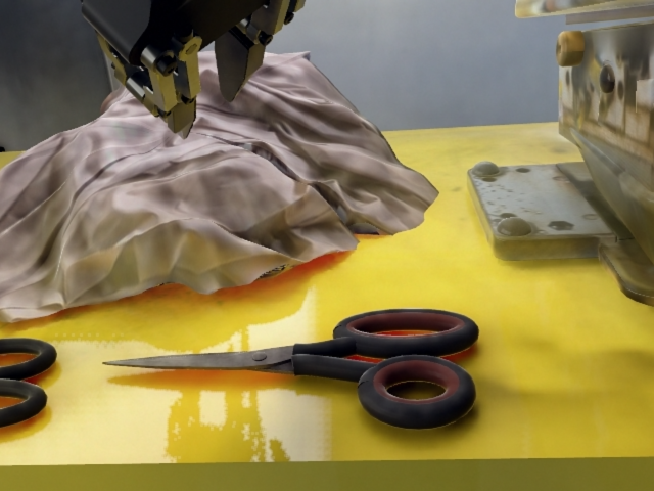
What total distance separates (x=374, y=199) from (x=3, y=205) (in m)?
0.27

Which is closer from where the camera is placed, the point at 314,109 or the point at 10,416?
the point at 10,416

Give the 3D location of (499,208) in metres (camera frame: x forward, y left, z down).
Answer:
(0.441, -0.120, -0.026)

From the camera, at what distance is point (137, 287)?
1.250 feet

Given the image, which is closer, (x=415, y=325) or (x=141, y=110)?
(x=415, y=325)

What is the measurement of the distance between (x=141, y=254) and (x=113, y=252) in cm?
2.1

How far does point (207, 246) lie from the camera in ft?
1.24

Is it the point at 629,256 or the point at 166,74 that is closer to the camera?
the point at 166,74

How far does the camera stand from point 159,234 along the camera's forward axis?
374 mm

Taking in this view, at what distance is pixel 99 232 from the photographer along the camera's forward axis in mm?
397

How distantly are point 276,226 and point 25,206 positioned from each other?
7.34 inches

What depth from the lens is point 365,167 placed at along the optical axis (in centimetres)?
49.2

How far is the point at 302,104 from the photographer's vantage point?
52.3 centimetres

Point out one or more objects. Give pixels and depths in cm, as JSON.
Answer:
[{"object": "red handled scissors", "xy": [415, 350], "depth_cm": 30.7}]

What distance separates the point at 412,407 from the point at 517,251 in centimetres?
16.8

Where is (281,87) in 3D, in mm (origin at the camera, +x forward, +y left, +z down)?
(537, 39, -134)

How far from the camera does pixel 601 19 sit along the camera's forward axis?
64.0cm

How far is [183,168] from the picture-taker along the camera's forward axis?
44.2cm
